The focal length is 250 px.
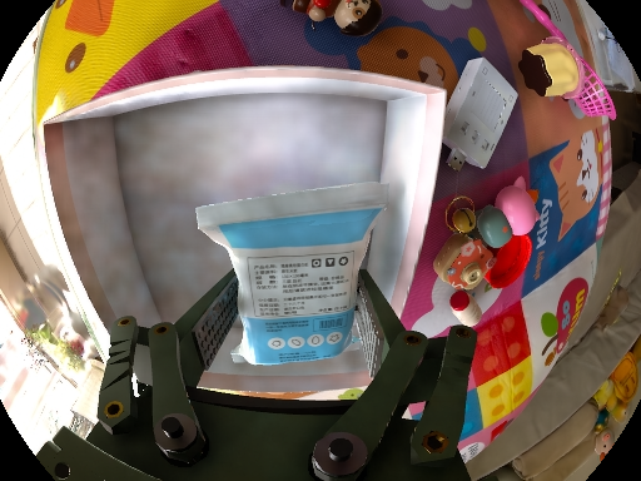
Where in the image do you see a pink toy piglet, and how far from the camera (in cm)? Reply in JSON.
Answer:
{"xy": [492, 223], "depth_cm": 16.5}

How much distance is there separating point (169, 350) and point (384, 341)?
0.073 m

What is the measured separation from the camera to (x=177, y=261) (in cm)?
17.4

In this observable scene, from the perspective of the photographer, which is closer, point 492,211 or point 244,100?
point 244,100

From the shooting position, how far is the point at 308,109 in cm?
13.7

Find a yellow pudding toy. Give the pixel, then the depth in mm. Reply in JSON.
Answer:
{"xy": [536, 63], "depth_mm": 100}

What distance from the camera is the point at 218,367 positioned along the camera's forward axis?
0.168m

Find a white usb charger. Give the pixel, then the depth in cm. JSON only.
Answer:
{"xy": [473, 123], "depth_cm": 13.2}

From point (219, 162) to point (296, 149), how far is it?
0.165 ft

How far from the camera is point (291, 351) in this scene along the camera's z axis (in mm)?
128

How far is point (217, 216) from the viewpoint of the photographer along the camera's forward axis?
11.1 centimetres

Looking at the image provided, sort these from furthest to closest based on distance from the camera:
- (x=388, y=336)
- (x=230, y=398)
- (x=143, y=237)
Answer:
1. (x=143, y=237)
2. (x=388, y=336)
3. (x=230, y=398)

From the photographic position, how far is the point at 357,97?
0.445 ft

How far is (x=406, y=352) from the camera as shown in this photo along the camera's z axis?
66 mm

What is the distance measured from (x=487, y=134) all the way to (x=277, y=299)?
0.575 feet

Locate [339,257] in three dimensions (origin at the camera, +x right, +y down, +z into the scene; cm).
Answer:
(0.9, 0.8, 11.1)

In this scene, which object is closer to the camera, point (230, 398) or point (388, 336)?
point (230, 398)

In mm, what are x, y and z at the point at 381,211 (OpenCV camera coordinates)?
(31, -15, 123)

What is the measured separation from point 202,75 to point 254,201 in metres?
0.061

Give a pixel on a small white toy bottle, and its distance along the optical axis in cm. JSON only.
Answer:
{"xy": [473, 316], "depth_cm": 21.1}

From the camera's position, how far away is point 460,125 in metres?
0.133
